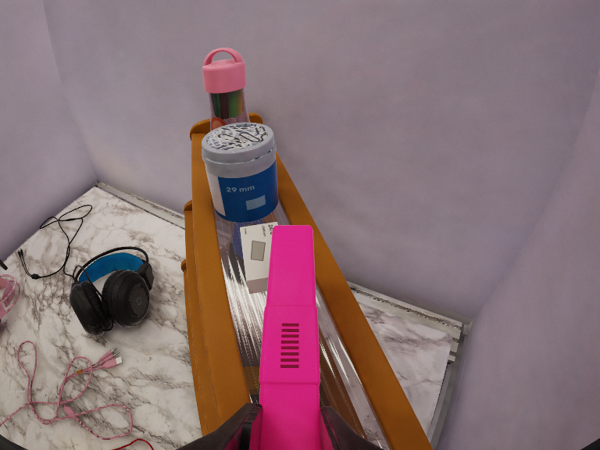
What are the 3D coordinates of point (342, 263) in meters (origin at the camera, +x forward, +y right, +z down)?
(0.578, 0.083, 0.075)

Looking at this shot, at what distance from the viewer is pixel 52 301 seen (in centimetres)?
51.2

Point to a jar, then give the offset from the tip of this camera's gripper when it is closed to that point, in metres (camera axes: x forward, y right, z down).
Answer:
[237,194], offset (0.134, -0.047, -0.097)

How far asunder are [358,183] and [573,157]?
1.004ft

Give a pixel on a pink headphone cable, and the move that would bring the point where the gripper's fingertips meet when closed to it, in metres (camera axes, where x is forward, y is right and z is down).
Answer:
[69, 410], offset (0.230, -0.388, 0.245)

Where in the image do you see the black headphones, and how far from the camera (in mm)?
(89, 307), 413 mm

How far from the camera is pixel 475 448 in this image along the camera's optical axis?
9.59 inches

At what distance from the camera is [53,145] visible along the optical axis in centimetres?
71.3

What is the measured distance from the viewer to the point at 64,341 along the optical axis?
0.445 m

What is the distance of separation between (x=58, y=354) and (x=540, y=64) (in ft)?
2.870

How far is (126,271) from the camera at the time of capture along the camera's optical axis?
468mm

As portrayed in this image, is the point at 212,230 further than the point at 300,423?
Yes

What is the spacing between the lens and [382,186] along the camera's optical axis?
424 millimetres

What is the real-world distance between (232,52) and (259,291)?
214 mm

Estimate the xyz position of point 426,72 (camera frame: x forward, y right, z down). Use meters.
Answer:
(0.294, 0.146, -0.175)

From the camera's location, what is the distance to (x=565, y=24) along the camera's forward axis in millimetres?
173

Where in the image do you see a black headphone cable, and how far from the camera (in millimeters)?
(35, 276), 550 millimeters

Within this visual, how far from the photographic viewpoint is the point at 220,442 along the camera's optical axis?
64 millimetres

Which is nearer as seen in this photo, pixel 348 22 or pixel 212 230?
pixel 212 230

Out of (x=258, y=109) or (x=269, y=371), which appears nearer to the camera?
(x=269, y=371)

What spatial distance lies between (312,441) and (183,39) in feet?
1.774
